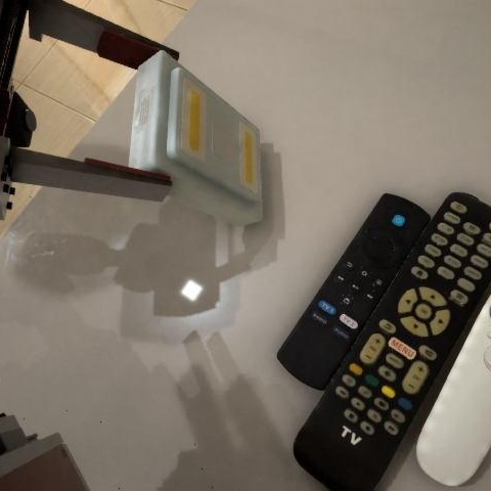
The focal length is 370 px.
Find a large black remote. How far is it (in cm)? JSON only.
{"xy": [411, 354], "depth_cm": 22.5}
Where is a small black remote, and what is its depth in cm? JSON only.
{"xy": [323, 326], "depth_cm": 24.2}
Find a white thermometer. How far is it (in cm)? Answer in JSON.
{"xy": [475, 397], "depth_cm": 20.8}
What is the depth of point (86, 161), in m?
0.183
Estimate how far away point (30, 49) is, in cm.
153.3
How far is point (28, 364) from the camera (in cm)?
28.6
